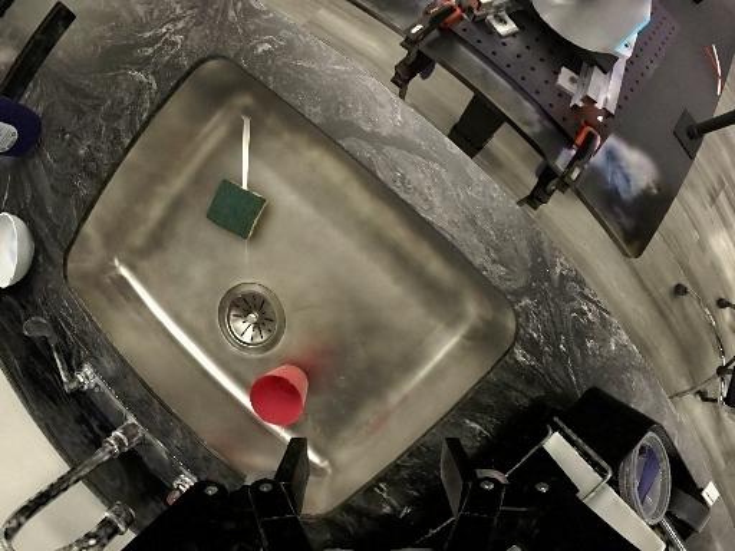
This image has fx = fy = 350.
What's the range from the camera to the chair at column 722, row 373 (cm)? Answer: 79.7 cm or so.
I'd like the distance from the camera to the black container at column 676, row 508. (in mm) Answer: Roughly 180 mm from the viewpoint.
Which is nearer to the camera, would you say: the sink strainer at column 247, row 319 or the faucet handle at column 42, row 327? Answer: The closer one is the faucet handle.
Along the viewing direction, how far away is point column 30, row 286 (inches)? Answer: Estimated at 15.1 in.
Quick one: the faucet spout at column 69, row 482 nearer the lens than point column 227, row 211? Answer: Yes.
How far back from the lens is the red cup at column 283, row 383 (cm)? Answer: 52.8 cm.
